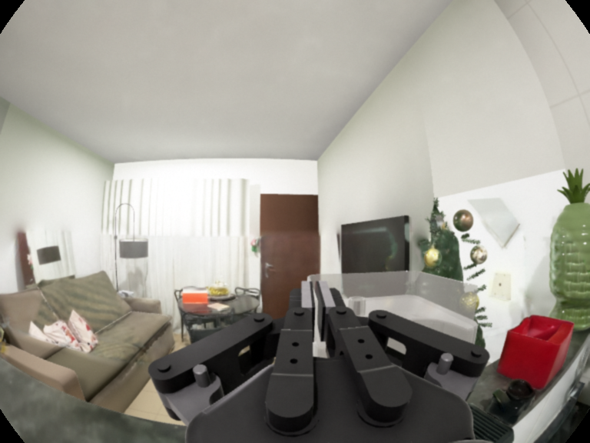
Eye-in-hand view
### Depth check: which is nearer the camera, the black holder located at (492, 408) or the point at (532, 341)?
black holder located at (492, 408)

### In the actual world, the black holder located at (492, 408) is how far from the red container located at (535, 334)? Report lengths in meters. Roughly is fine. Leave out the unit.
0.23

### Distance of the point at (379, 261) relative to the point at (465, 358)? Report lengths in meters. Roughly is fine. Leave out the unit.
1.76

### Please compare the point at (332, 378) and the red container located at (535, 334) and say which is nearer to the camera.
point at (332, 378)

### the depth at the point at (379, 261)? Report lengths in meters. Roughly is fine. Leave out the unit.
1.71

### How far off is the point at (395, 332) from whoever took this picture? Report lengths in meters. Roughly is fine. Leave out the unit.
0.09

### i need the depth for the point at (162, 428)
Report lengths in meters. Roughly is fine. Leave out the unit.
0.20

